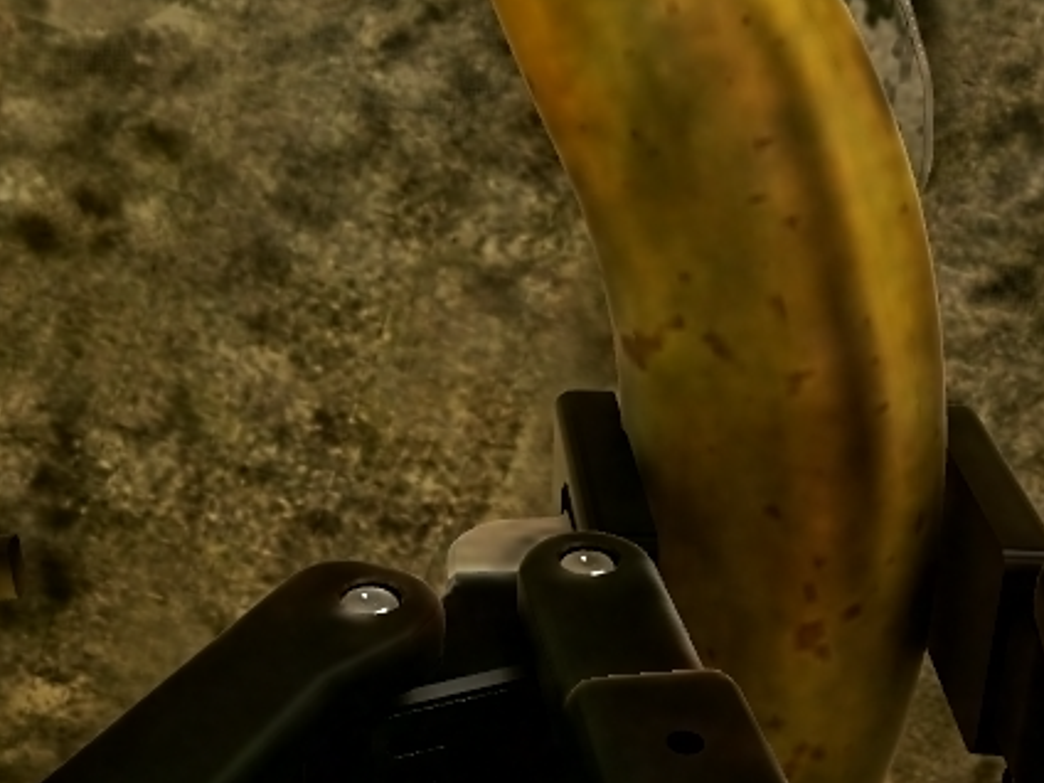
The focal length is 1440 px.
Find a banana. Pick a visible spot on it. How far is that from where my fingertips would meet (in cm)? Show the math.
Where the fingertips would meet: at (751, 467), depth ≈ 17.0 cm
Banana: at (764, 481), depth ≈ 14.1 cm
Ahead = object depth - fingertip depth = 14.1 - 17.0 = -2.9 cm
Right of the fingertips ≈ -0.4 cm
Down from the fingertips ≈ -0.2 cm
Distance = sqrt(ahead^2 + right^2 + down^2) = sqrt((-2.9)^2 + (-0.4)^2 + (-0.2)^2) = 2.9 cm
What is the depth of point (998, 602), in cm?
13.2
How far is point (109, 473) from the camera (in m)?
0.252
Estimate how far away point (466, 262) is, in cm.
24.3
